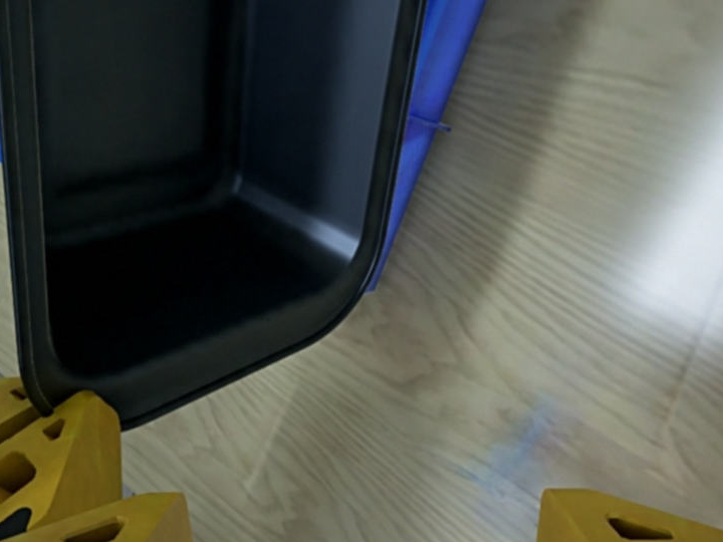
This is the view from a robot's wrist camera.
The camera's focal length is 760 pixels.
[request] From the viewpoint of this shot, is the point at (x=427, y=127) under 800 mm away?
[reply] Yep.
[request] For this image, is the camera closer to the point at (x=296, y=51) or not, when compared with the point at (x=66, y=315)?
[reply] Nope.
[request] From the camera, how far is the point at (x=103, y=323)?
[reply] 208 mm.
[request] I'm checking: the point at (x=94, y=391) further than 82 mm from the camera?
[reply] Yep.
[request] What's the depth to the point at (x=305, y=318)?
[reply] 248 mm.
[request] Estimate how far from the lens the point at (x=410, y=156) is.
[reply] 384 mm.
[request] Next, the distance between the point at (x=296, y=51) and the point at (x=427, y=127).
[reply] 157 mm.
